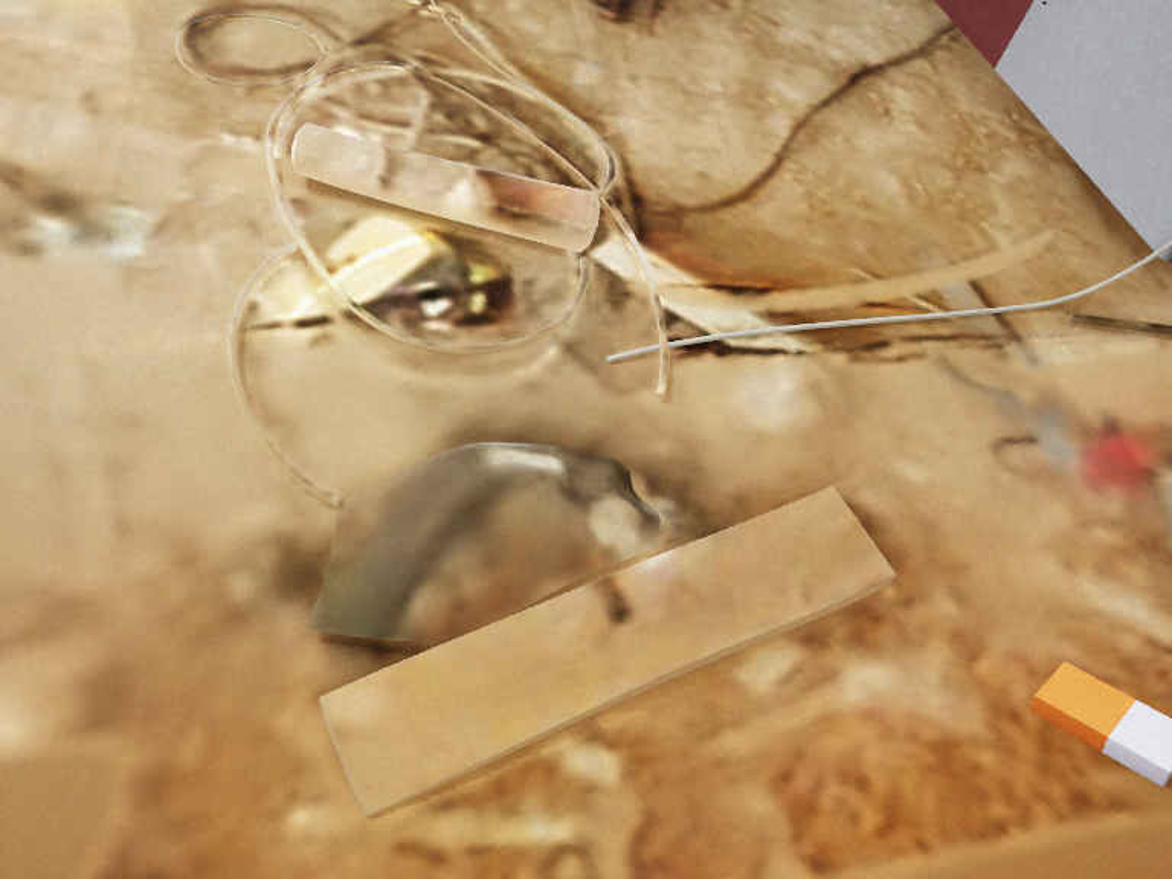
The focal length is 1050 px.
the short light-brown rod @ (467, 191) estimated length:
27.2cm.
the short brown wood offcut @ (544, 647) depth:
71.6cm.
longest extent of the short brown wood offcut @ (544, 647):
41.5cm.
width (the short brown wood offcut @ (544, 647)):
8.5cm.
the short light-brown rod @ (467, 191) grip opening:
4.9cm.
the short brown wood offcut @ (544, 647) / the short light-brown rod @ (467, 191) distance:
41.7cm.
